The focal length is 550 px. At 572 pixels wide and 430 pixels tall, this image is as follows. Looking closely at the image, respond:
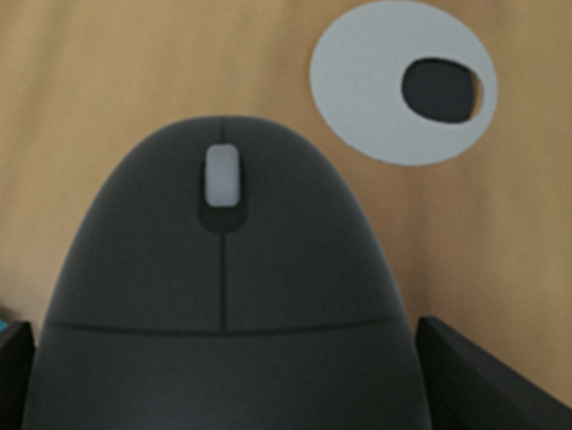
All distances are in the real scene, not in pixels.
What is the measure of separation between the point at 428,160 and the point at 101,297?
0.462 feet

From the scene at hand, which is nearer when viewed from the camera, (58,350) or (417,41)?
(58,350)

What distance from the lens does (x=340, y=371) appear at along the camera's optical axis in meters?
0.08

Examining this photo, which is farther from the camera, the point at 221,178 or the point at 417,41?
the point at 417,41

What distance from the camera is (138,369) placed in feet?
0.26

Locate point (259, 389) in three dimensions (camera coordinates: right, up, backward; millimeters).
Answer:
(-4, -24, -78)

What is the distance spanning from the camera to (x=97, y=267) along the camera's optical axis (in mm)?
91

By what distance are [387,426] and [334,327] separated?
0.050 feet

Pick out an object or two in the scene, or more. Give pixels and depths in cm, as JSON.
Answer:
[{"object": "grey cable hole cover", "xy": [340, 72], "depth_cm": 20.4}]

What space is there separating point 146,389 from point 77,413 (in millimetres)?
11

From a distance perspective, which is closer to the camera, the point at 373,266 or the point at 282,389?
the point at 282,389

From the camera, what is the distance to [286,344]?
8.2 centimetres

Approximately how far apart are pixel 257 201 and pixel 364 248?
0.02m

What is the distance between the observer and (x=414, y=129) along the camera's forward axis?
201 mm

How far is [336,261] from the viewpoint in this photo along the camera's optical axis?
0.09 meters

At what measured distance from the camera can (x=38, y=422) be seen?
8.3 cm

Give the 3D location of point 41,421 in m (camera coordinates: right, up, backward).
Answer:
(-0.037, -0.031, -0.082)

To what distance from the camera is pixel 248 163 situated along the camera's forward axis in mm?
106
